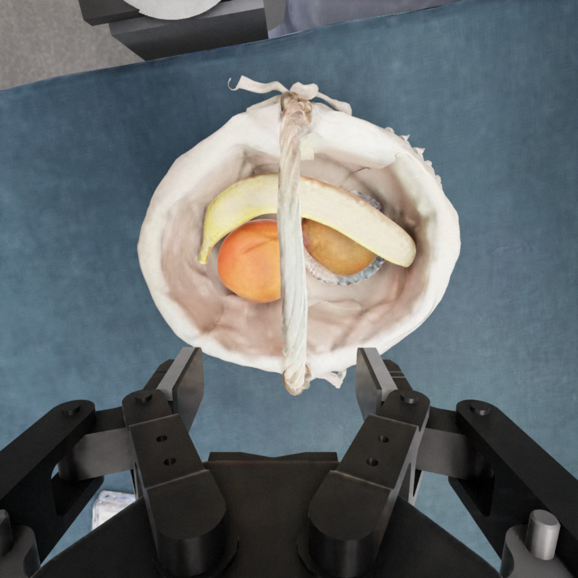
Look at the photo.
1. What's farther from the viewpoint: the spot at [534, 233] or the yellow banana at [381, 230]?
spot at [534, 233]
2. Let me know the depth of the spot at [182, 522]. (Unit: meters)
0.070
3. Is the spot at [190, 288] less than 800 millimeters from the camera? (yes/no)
yes
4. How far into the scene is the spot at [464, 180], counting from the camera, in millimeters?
414
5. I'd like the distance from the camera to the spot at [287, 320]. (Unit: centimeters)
21.8
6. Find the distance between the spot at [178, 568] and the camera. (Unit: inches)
2.7
